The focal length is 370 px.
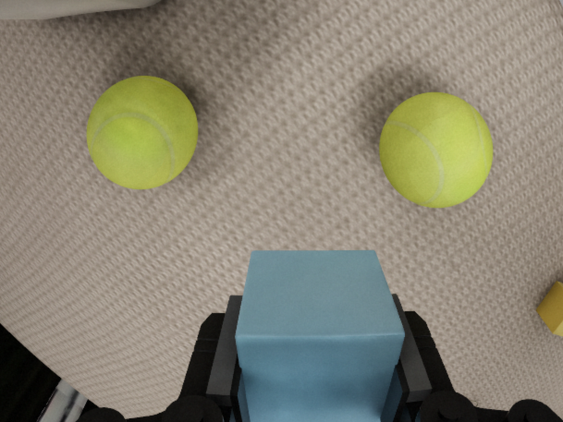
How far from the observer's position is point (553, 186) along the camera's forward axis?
0.764ft

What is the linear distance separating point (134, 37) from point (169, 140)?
0.092m

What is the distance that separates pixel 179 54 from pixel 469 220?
235 millimetres

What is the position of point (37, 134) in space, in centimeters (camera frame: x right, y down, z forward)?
(-19.2, -6.1, 24.0)

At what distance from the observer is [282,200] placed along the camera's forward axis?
0.827 ft

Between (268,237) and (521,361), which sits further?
(521,361)

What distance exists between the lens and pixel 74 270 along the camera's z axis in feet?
0.948

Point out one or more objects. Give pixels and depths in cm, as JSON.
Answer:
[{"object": "blue cube", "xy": [305, 325], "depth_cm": 7.3}, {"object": "yellow tennis ball", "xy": [134, 141], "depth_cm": 17.2}]

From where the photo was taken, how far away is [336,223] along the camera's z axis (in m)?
0.256

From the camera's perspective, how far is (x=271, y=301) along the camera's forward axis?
0.080 m

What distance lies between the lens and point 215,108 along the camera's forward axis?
22.8 centimetres

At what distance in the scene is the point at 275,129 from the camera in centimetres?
23.2

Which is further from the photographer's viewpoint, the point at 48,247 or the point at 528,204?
the point at 48,247

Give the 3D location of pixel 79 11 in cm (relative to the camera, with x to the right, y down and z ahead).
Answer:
(-13.2, -13.0, 18.8)

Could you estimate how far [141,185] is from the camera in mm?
193

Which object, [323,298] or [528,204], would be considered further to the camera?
[528,204]

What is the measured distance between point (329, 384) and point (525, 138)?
0.783ft

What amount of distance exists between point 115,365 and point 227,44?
1.074 feet
